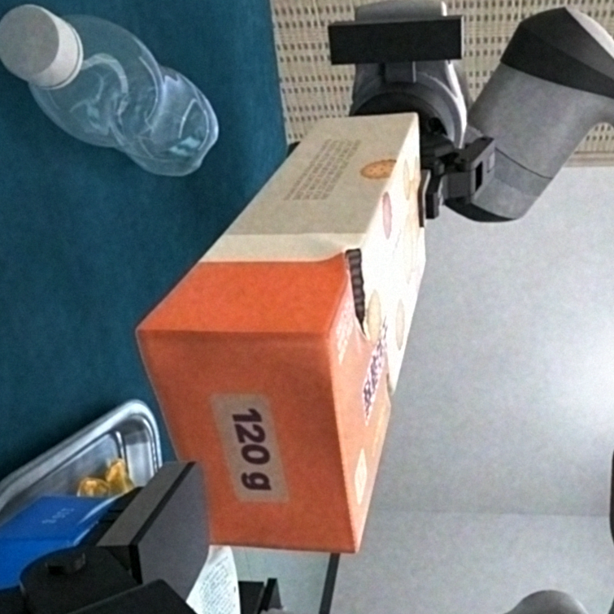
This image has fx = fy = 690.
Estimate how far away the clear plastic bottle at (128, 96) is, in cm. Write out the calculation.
Real size ≈ 5.4 cm
Edge pixels: (105, 147), (150, 51)
Apparent size = √((150 − 105)² + (147 − 51)²) = 106 px
Distance = focal length × real size ÷ apparent size = 690 × 5.4 ÷ 106 = 35.2 cm
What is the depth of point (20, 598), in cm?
10.0
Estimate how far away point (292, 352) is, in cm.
18.5
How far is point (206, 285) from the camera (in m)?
0.207
